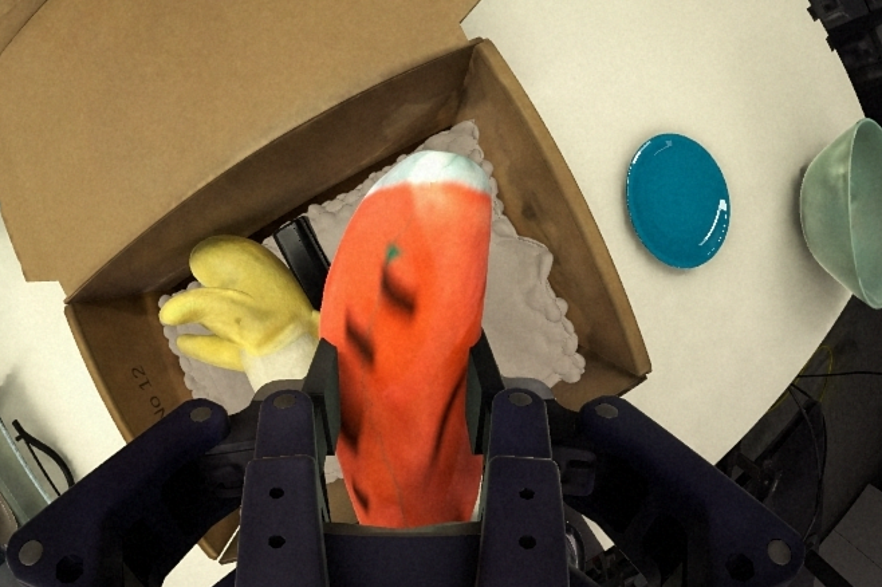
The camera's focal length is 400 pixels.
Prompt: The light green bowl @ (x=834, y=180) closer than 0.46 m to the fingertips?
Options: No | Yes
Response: Yes

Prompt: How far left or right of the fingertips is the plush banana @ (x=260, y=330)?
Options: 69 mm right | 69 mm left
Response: 69 mm left

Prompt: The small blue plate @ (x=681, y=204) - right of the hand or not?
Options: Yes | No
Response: Yes

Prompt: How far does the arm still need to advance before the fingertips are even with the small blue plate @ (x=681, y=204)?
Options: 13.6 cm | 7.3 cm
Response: 13.6 cm

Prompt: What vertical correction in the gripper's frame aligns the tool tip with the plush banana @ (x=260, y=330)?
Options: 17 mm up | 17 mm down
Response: 17 mm down

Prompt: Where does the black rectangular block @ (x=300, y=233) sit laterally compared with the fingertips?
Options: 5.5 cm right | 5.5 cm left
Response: 5.5 cm left

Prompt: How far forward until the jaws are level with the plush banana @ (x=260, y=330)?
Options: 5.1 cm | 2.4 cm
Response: 5.1 cm

